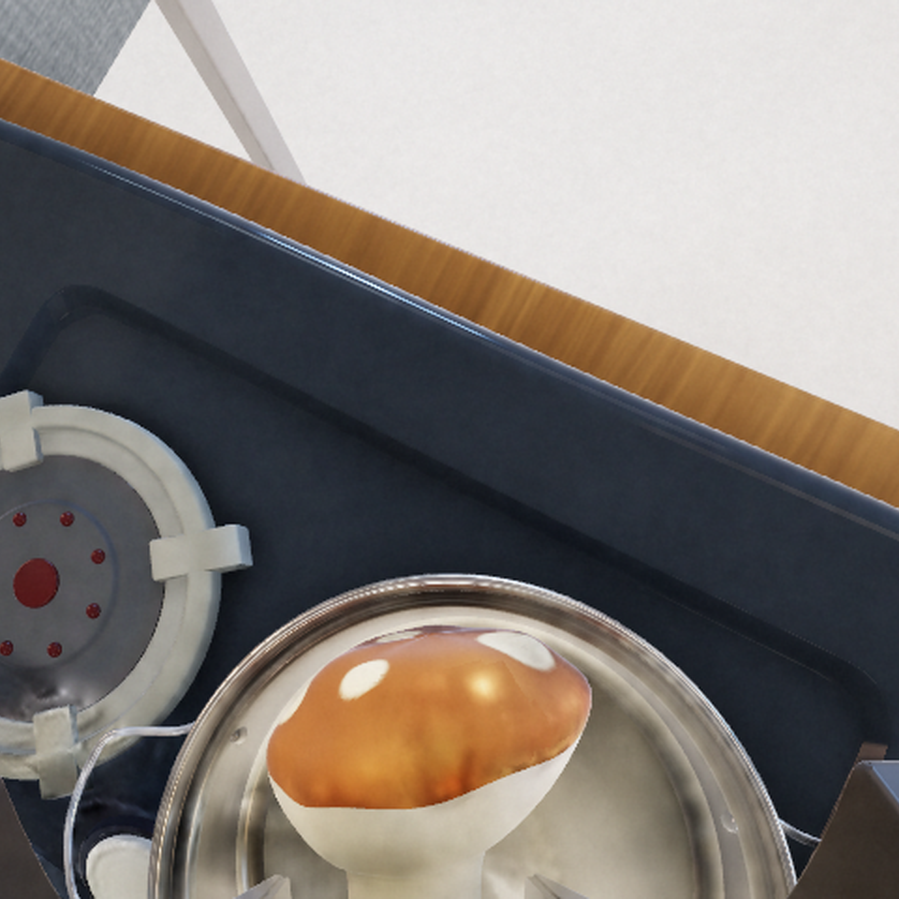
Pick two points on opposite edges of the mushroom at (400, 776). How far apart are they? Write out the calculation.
Real size ≈ 4.2 cm
Endpoints: (342, 868), (496, 628)
Apparent size = sqrt((496 - 342)^2 + (868 - 628)^2) = 285 px
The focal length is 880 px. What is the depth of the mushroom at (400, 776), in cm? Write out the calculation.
Distance = focal length * real size / apparent size = 880 * 4.2 / 285 = 13.0 cm
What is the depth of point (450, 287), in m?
0.241
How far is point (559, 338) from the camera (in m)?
0.231
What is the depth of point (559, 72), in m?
0.997
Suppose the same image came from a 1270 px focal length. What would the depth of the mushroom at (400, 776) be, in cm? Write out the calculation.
Distance = focal length * real size / apparent size = 1270 * 4.2 / 285 = 18.7 cm
